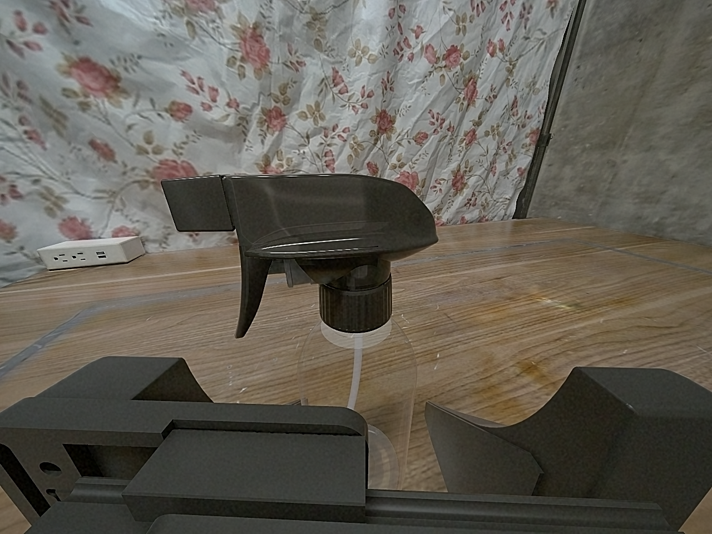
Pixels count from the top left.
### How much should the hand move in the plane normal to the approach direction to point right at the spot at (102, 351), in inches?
left 11.8 / down 1.8

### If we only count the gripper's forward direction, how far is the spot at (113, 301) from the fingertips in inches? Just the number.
7.8

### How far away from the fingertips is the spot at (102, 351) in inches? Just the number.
12.5

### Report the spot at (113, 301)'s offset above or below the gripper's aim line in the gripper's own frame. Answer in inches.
down 1.4

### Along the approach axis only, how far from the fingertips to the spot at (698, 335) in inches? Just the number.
5.2

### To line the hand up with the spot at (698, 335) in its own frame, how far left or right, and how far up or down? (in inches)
right 15.4 / down 1.2

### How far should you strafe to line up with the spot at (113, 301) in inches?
left 15.7

